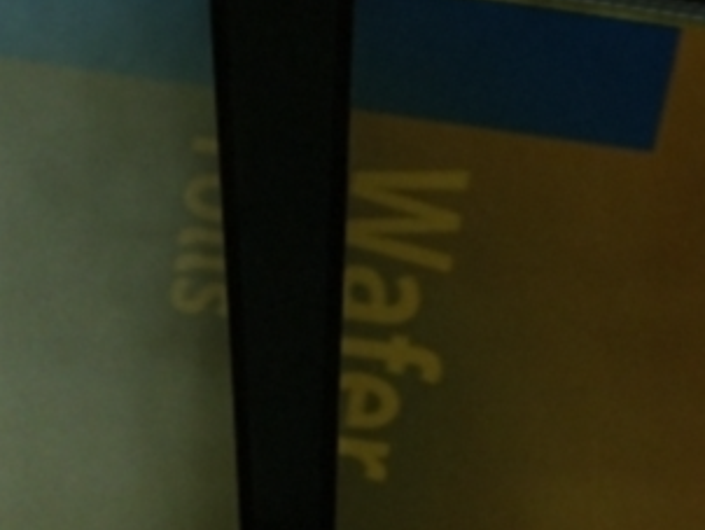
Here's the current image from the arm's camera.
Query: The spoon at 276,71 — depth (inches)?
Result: Maybe 3.7 inches.
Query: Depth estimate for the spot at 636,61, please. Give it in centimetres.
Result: The camera is 15.4 centimetres from the spot at 636,61.
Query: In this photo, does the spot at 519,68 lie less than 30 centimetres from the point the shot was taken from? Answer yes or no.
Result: yes
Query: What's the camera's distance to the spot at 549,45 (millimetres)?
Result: The spot at 549,45 sits about 153 millimetres away.
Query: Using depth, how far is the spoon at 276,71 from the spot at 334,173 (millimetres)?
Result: About 7 millimetres, straight-line.
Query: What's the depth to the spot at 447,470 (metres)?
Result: Depth: 0.163 metres.
